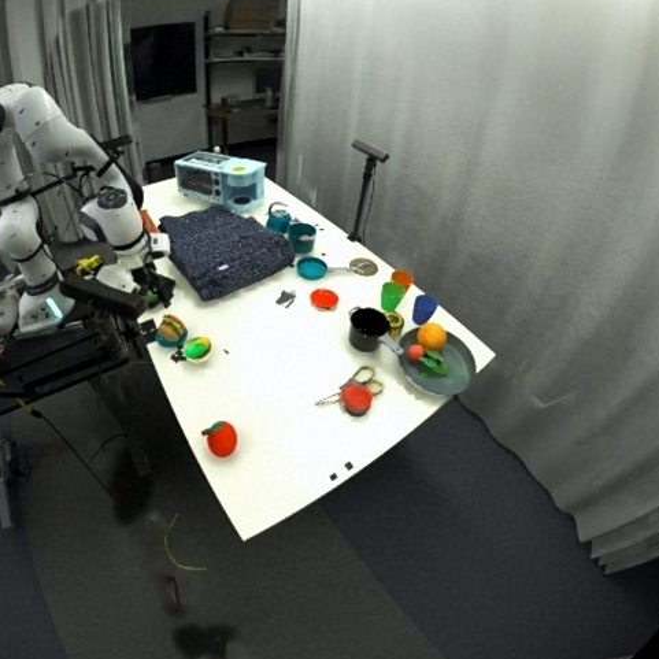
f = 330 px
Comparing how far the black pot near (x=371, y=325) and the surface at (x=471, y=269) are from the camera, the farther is the surface at (x=471, y=269).
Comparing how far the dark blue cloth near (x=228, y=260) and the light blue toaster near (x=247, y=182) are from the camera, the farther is the light blue toaster.
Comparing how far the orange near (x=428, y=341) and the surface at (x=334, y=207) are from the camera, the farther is the surface at (x=334, y=207).
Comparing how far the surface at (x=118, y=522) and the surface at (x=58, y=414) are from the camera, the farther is the surface at (x=58, y=414).
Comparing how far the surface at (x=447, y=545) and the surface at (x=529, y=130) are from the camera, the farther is the surface at (x=447, y=545).
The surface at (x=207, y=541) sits 1162 millimetres from the camera.
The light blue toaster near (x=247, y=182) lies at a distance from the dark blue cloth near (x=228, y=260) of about 498 millimetres.
